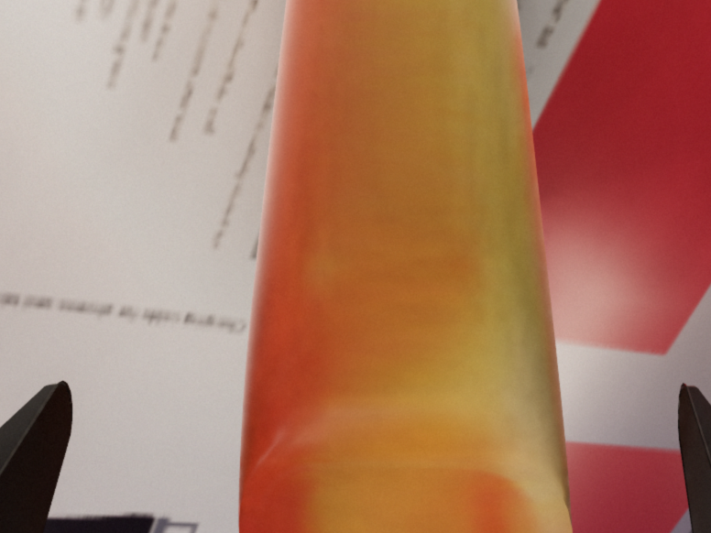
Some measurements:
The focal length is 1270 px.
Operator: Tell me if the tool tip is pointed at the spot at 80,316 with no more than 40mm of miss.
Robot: No.
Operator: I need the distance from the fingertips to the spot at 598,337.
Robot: 131mm.
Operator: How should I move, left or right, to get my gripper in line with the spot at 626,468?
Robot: Right.
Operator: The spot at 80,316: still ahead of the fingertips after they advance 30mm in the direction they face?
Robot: Yes.
